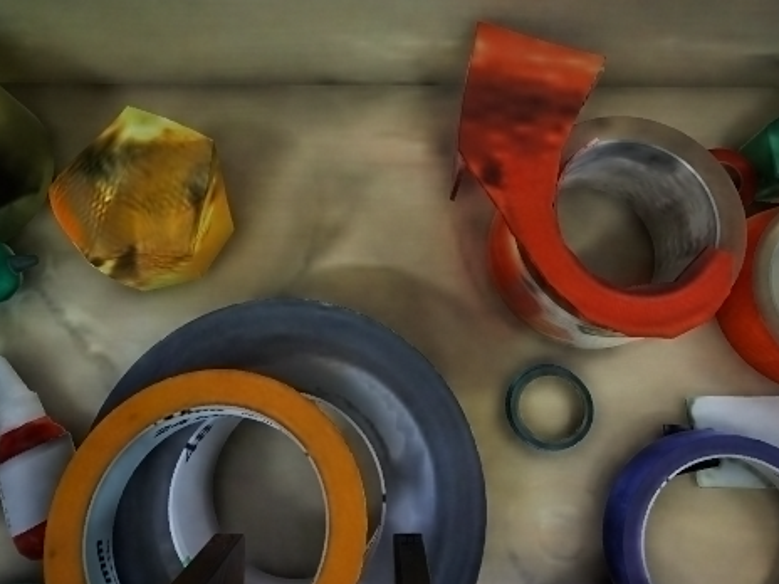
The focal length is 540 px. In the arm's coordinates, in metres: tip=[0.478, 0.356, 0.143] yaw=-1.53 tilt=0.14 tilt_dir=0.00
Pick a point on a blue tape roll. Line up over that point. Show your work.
Blue tape roll: pixel (638, 484)
Where the gripper would land: (342, 530)
Gap right in the image ~ 0.118 m
Gap up in the image ~ 0.008 m
Image right, in the arm's axes = (cos(yaw), sin(yaw)) = (cos(-1.53), sin(-1.53)) = (0.041, -0.999)
Image up, in the arm's axes = (-sin(yaw), cos(yaw)) = (0.999, 0.041)
Move = gap right * image right + gap up * image up = 0.118 * (0.041, -0.999) + 0.008 * (0.999, 0.041) = (0.013, -0.118) m
Target = tip + move = (0.478, 0.356) + (0.013, -0.118) = (0.491, 0.238) m
Length of the move = sqrt(0.013**2 + (-0.118)**2) = 0.119 m
Lined up before moving (within 0.02 m)? 0.119 >= 0.02, so no
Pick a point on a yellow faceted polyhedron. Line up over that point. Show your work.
Yellow faceted polyhedron: pixel (146, 190)
Where the gripper would land: (342, 530)
Gap right in the image ~ -0.085 m
Gap up in the image ~ 0.127 m
Image right, in the arm's axes = (cos(yaw), sin(yaw)) = (cos(-1.53), sin(-1.53)) = (0.041, -0.999)
Image up, in the arm's axes = (-sin(yaw), cos(yaw)) = (0.999, 0.041)
Move = gap right * image right + gap up * image up = -0.085 * (0.041, -0.999) + 0.127 * (0.999, 0.041) = (0.123, 0.090) m
Target = tip + move = (0.478, 0.356) + (0.123, 0.090) = (0.601, 0.446) m
Length of the move = sqrt(0.123**2 + 0.090**2) = 0.152 m
Lined up before moving (within 0.02 m)? 0.152 >= 0.02, so no
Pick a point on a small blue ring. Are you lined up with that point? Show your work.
Small blue ring: pixel (512, 415)
Where the gripper would land: (342, 530)
Gap right in the image ~ 0.070 m
Gap up in the image ~ 0.036 m
Image right, in the arm's axes = (cos(yaw), sin(yaw)) = (cos(-1.53), sin(-1.53)) = (0.041, -0.999)
Image up, in the arm's axes = (-sin(yaw), cos(yaw)) = (0.999, 0.041)
Move = gap right * image right + gap up * image up = 0.070 * (0.041, -0.999) + 0.036 * (0.999, 0.041) = (0.039, -0.068) m
Target = tip + move = (0.478, 0.356) + (0.039, -0.068) = (0.517, 0.288) m
Length of the move = sqrt(0.039**2 + (-0.068)**2) = 0.078 m
Lined up (within 0.02 m)? 0.078 >= 0.02, so no
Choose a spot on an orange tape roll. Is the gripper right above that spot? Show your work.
Orange tape roll: pixel (106, 455)
Where the gripper would land: (342, 530)
Gap right in the image ~ -0.078 m
Gap up in the image ~ 0.023 m
Image right, in the arm's axes = (cos(yaw), sin(yaw)) = (cos(-1.53), sin(-1.53)) = (0.041, -0.999)
Image up, in the arm's axes = (-sin(yaw), cos(yaw)) = (0.999, 0.041)
Move = gap right * image right + gap up * image up = -0.078 * (0.041, -0.999) + 0.023 * (0.999, 0.041) = (0.020, 0.079) m
Target = tip + move = (0.478, 0.356) + (0.020, 0.079) = (0.498, 0.435) m
Length of the move = sqrt(0.020**2 + 0.079**2) = 0.081 m
Lined up (within 0.02 m)? 0.081 >= 0.02, so no
